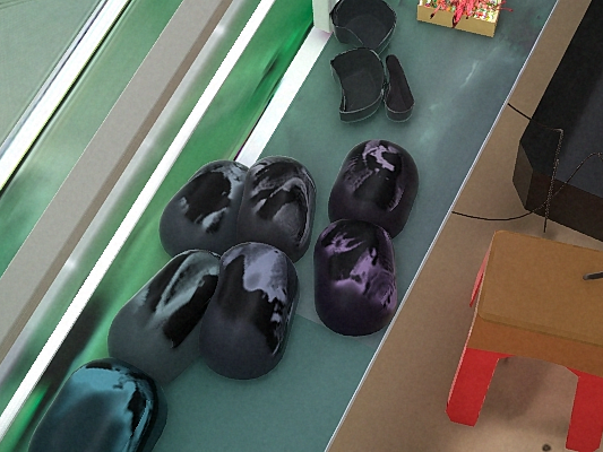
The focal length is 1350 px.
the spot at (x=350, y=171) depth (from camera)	8.5 ft
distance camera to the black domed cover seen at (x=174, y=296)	8.1 ft
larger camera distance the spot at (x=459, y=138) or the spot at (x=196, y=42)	The spot at (x=459, y=138)
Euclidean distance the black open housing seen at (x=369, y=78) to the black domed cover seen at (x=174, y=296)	2.2 ft
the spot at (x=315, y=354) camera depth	8.3 ft
